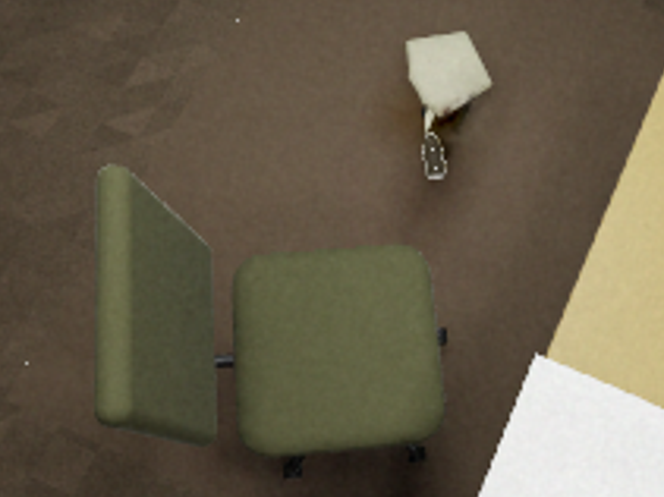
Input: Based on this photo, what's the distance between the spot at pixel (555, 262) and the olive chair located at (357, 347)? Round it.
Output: about 0.8m
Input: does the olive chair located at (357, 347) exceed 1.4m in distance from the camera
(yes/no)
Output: yes
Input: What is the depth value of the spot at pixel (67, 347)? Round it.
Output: about 2.3m
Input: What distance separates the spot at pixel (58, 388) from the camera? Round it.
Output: about 2.2m
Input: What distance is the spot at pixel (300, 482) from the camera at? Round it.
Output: about 2.1m
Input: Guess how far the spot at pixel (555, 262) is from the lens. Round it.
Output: about 2.3m
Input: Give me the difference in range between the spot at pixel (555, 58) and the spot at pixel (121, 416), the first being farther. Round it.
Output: about 1.3m
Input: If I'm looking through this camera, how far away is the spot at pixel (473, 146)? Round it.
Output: about 2.4m
